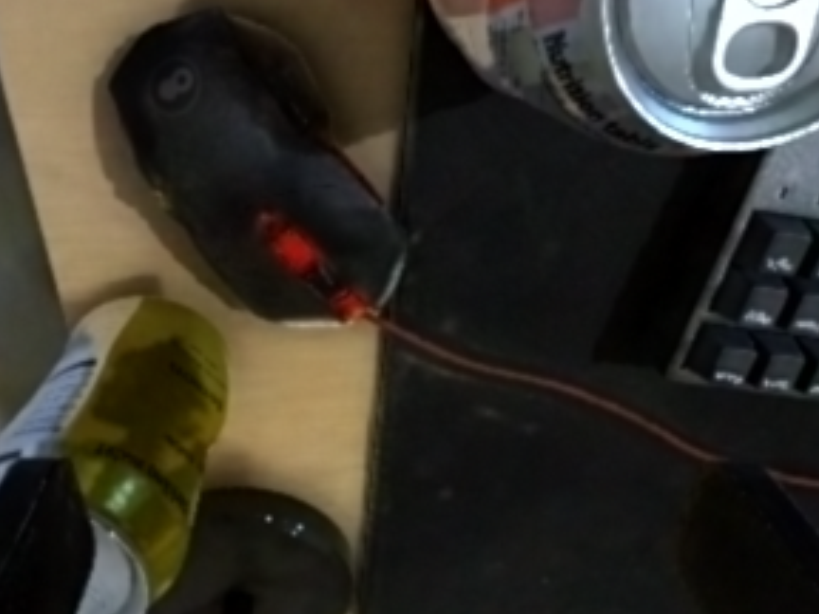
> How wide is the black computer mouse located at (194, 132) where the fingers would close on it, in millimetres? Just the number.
60
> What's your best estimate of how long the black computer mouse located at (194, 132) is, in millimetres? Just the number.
120
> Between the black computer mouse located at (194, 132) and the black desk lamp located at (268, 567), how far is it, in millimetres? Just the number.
214
